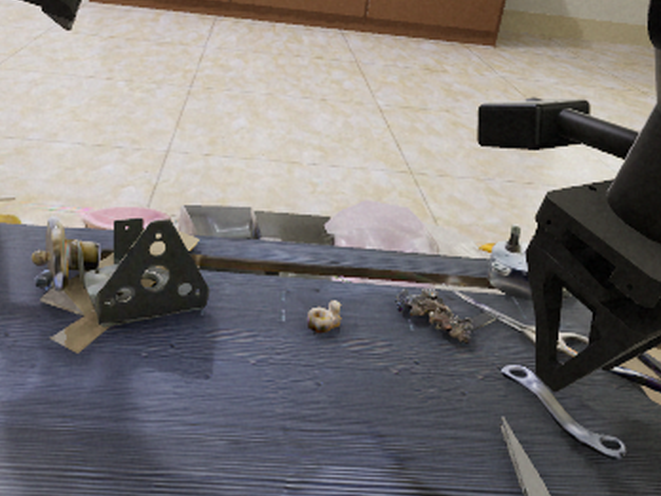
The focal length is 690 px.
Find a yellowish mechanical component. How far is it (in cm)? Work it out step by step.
Position in the image: (67, 259)
Edges: (52, 216), (57, 290)
Apparent span = sqrt((57 - 52)^2 + (290 - 216)^2) = 74 px
Physical span: about 4.7 cm
Distance from the camera = focal length * physical span / apparent span = 690 * 4.7 / 74 = 43.8 cm
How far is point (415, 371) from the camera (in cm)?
39.1
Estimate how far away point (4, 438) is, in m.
0.31
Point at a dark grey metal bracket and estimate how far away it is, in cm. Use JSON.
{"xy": [156, 299], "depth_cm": 39.9}
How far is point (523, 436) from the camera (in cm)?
35.3
